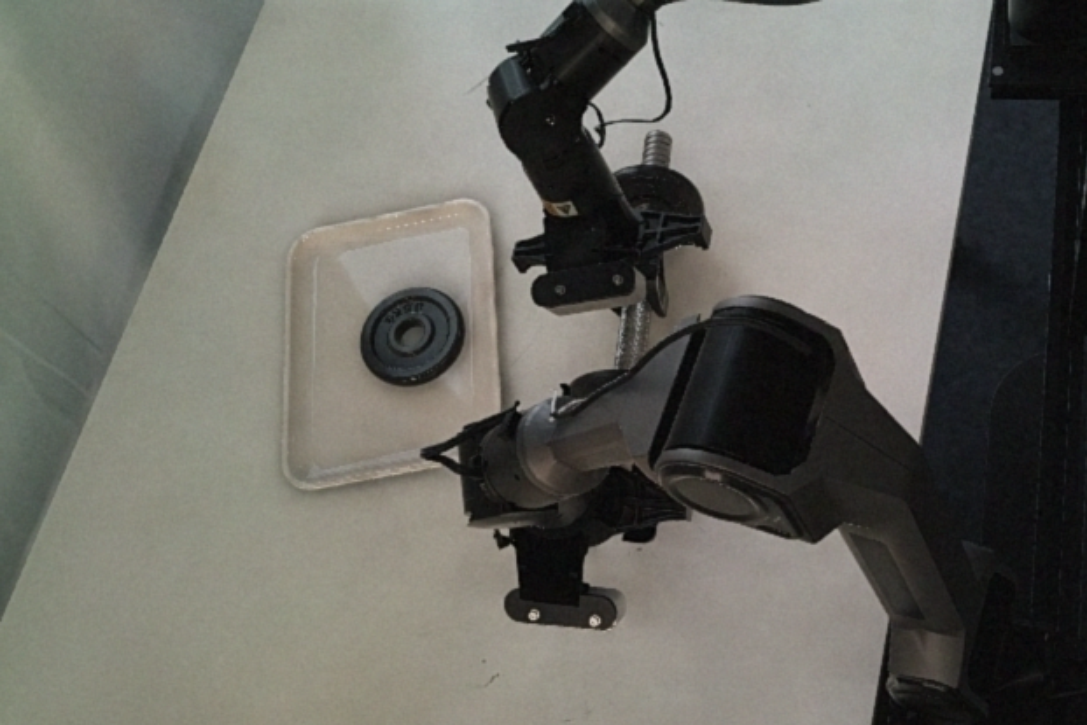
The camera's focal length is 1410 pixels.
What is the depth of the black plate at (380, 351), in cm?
127.6
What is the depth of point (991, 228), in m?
2.019
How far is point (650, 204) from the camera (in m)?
1.187
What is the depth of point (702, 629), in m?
1.081
